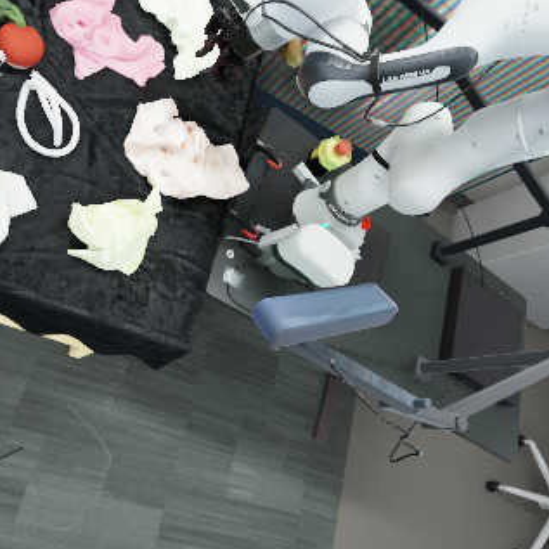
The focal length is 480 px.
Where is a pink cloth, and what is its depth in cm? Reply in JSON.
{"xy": [101, 30], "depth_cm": 101.8}
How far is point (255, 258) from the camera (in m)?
1.194
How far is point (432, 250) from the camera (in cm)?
152.9
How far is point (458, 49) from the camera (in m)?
0.678
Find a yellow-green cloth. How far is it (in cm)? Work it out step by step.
Pixel: (120, 246)
Endpoints: (69, 226), (153, 230)
Apparent size = sqrt((153 - 69)^2 + (230 - 226)^2) = 84 px
Physical size ≈ 15.5 cm
Distance = focal length * physical size / apparent size = 480 * 15.5 / 84 = 88.6 cm
